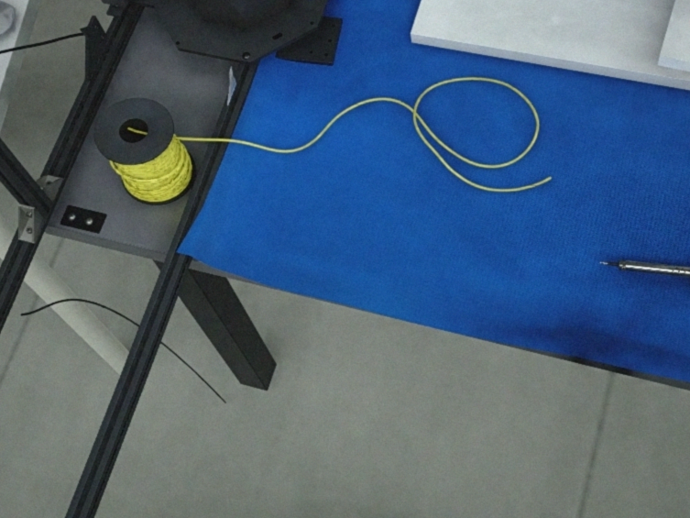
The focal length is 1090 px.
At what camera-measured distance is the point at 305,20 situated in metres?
1.18

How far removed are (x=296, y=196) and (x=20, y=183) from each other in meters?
0.27

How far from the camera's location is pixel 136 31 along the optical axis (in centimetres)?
123.8

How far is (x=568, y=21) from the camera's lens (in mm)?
1147

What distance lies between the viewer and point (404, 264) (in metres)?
1.08

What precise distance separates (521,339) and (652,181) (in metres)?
0.21

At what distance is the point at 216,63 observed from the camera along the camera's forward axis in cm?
120.6

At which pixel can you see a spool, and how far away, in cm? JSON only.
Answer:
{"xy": [150, 180], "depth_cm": 109.8}

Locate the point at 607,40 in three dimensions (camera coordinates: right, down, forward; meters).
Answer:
(0.271, -0.226, 1.131)

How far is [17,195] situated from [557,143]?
1.795 feet

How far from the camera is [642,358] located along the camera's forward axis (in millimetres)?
1008

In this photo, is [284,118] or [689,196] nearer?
[689,196]

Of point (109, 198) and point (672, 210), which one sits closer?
point (672, 210)

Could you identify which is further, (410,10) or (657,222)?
(410,10)

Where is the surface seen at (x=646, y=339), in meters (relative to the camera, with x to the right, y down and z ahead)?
(0.280, 0.075, 1.015)

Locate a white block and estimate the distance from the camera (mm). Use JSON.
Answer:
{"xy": [686, 34], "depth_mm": 1073}

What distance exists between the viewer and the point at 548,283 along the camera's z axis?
1.05 metres

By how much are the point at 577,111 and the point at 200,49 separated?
408 millimetres

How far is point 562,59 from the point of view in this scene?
1.13m
